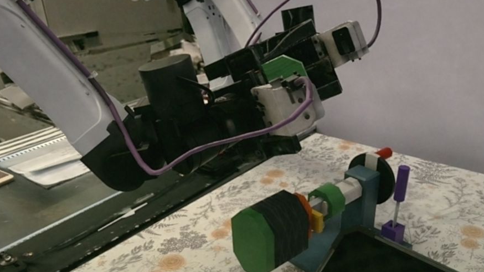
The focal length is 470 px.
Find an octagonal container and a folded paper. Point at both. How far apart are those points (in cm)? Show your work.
Octagonal container: pixel (258, 245), depth ≈ 59.5 cm
Folded paper: pixel (56, 168), depth ≈ 104.6 cm
Gap across the image ≈ 45.6 cm
Depth gap = 104.6 − 59.5 = 45.1 cm
Straight-line distance = √(gap across the image² + depth gap²) = √(45.6² + 45.1²) = 64.1 cm
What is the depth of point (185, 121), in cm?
49.4
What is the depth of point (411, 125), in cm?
112.2
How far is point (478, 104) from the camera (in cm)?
101.4
